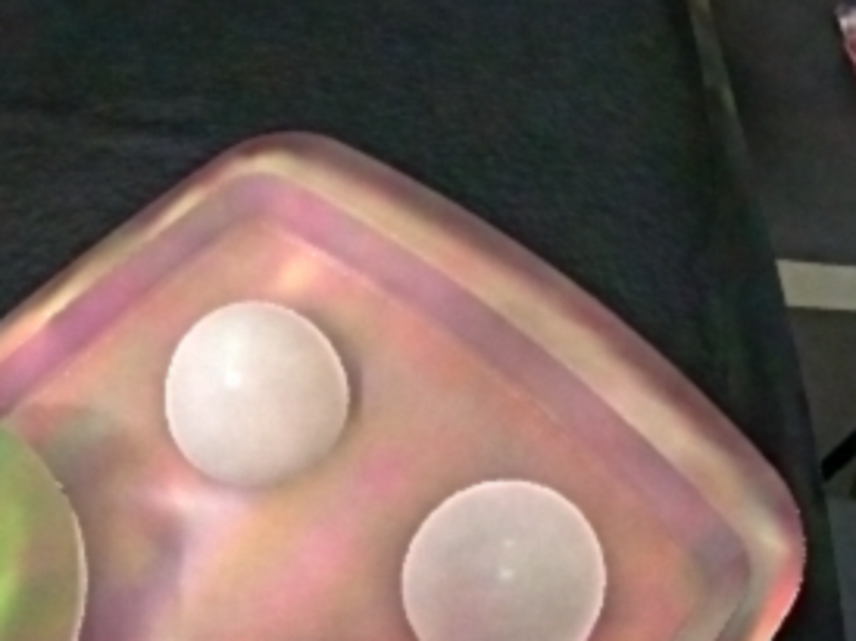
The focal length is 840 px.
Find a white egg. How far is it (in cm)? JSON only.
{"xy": [267, 373], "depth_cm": 14.3}
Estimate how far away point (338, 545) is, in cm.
14.9
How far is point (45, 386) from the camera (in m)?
0.165
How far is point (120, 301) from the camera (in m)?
0.171
